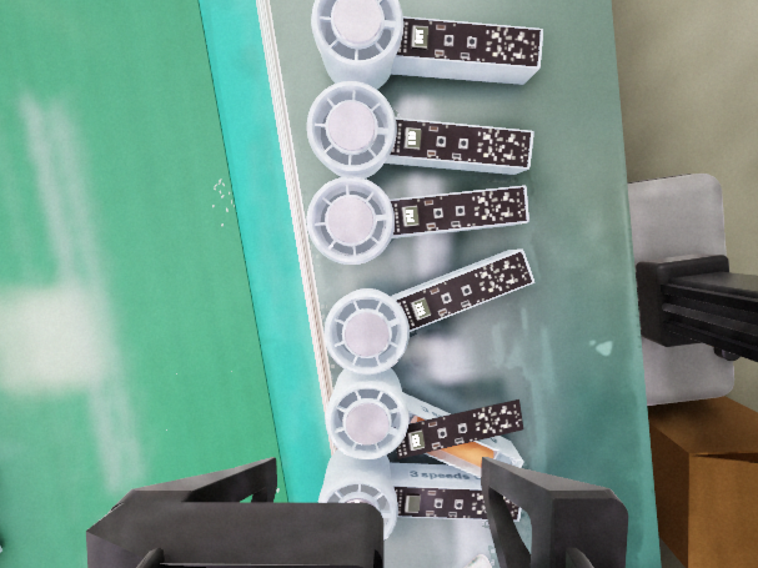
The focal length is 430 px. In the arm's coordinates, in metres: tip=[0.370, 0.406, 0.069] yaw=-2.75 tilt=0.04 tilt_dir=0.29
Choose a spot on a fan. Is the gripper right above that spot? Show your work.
Fan: pixel (342, 36)
Where the gripper would land: (391, 389)
Error right in the image: about -0.028 m
Error up in the image: about 0.225 m
Image right, in the arm's axes = (cos(yaw), sin(yaw)) = (cos(-2.75), sin(-2.75)) = (-0.924, -0.382)
Image up, in the arm's axes = (-sin(yaw), cos(yaw)) = (0.382, -0.924)
Move = error right * image right + error up * image up = -0.028 * (-0.924, -0.382) + 0.225 * (0.382, -0.924) = (0.112, -0.197) m
Goal = tip + move = (0.370, 0.406) + (0.112, -0.197) = (0.482, 0.209) m
Length of the move = sqrt(0.112^2 + (-0.197)^2) = 0.227 m
Lined up (within 0.02 m)? 0.227 >= 0.02, so no
